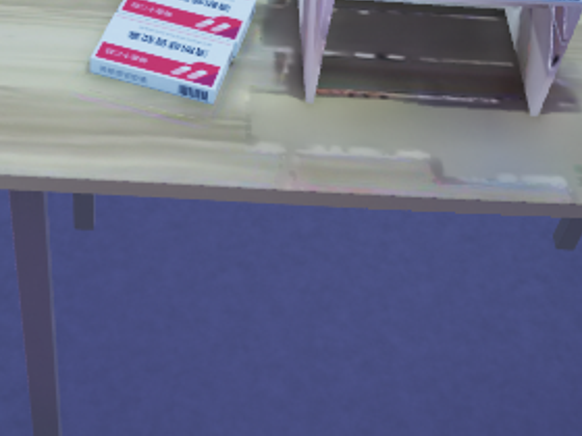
| distance camera to pixel (537, 44) | 118 cm |
| pixel (556, 38) camera range | 113 cm |
| sensor-to-pixel (206, 63) distance | 115 cm |
| pixel (206, 17) distance from viewpoint | 119 cm |
| estimated depth of pixel (235, 32) | 118 cm |
| pixel (543, 36) depth value | 116 cm |
